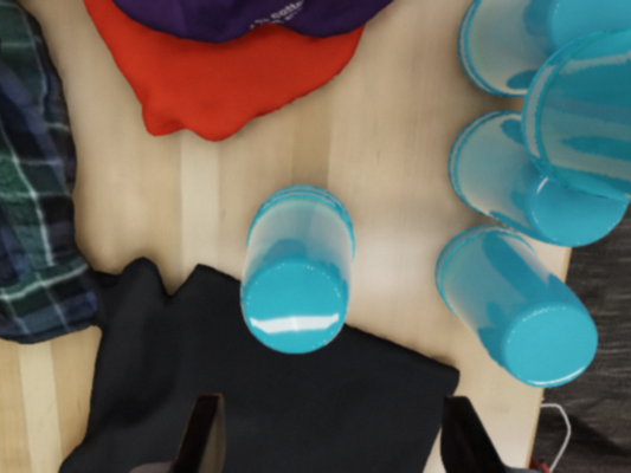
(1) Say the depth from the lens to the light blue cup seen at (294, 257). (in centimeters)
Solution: Depth: 25.4 cm.
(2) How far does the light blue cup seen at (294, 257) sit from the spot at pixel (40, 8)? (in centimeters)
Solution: My estimate is 25.0 cm.
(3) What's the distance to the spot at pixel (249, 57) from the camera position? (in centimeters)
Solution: 33.0 cm from the camera.
